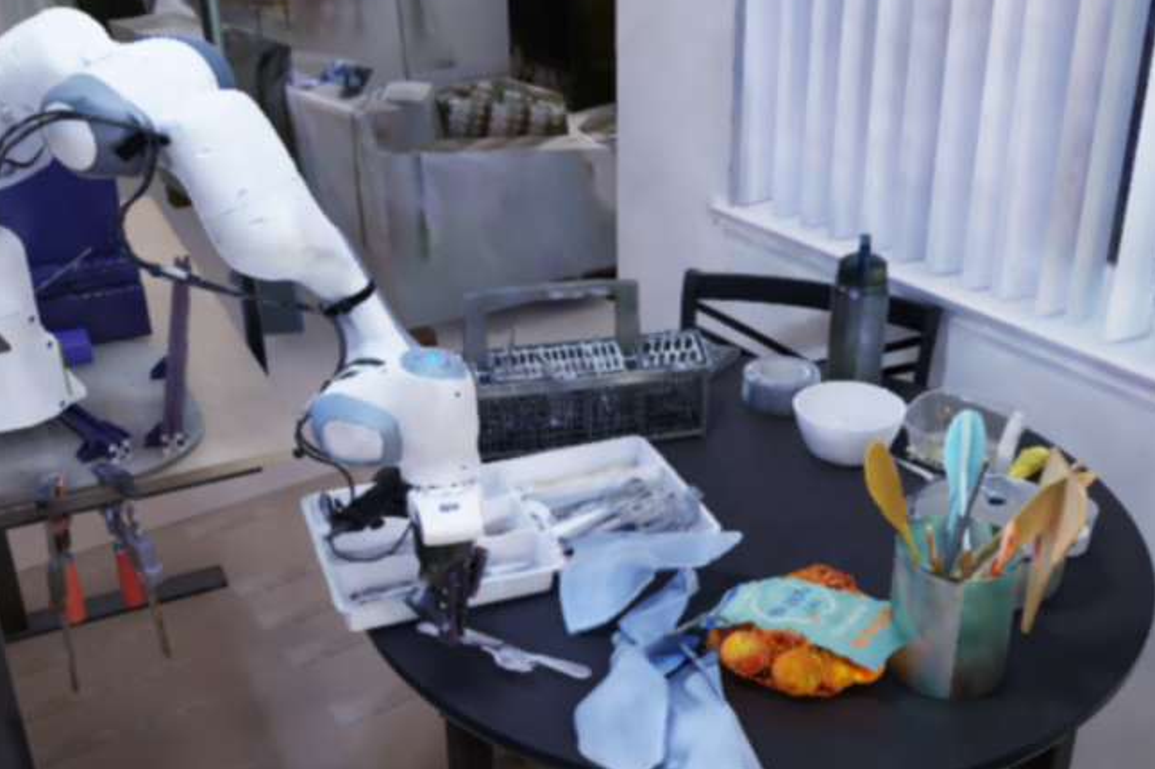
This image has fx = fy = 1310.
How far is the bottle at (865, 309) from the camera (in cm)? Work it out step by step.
Real span ~ 8.2 cm
Edge pixels: (831, 307), (886, 311)
Span in pixels = sqrt((886 - 831)**2 + (311 - 307)**2) = 55 px
Depth = focal length * real span / span in pixels = 1310 * 8.2 / 55 = 195.3 cm
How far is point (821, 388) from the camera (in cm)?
198.9
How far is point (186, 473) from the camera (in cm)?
164.9
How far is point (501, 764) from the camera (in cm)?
242.6
